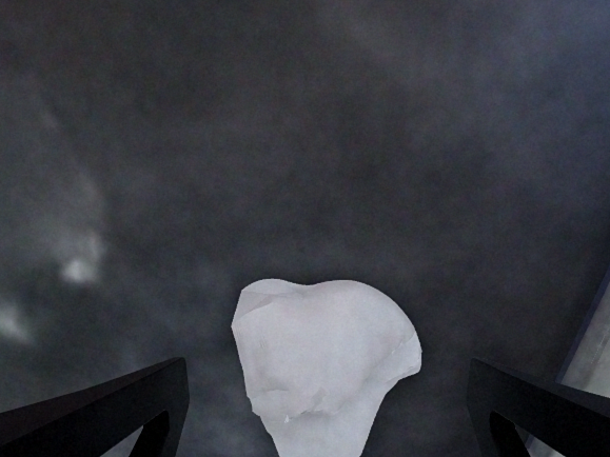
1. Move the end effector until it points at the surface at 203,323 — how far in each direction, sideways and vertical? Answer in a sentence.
In the wrist camera view, aligning the jaws with the surface at 203,323 takes a move of 3.7 centimetres left and 0.8 centimetres up.
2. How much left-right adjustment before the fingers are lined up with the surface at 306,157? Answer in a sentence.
To line the gripper up with the surface at 306,157, it needs to move 0.5 centimetres left.
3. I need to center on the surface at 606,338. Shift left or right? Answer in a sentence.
The side of the gripper that the surface at 606,338 is on is the right.
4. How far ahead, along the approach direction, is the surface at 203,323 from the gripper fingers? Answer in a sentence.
Only counting the approach direction, the surface at 203,323 is forward of the fingertip plane by 1.6 centimetres.
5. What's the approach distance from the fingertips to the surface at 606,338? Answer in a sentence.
The along-axis distance from the fingertips to the surface at 606,338 works out to 0.7 centimetres.
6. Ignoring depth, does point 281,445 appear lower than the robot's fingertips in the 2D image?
Yes.
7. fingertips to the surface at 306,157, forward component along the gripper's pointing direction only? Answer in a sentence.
The fingertips would draw level with the surface at 306,157 after a forward move of 0.6 centimetres.
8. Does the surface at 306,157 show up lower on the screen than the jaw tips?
No.
